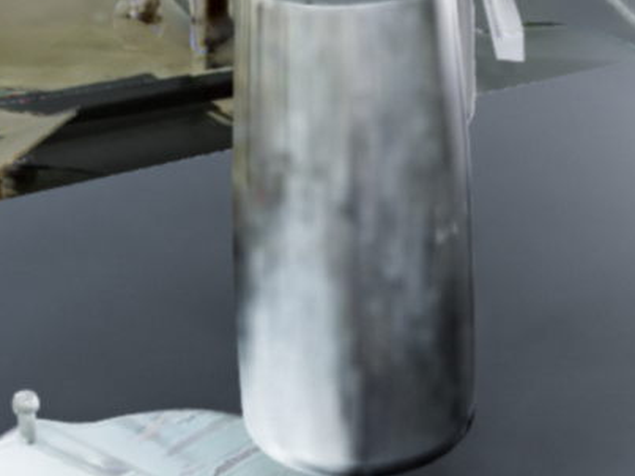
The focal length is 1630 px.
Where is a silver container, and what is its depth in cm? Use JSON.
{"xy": [317, 13], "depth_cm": 55.9}
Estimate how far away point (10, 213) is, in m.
0.99
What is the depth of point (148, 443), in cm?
73.0
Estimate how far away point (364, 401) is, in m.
0.62
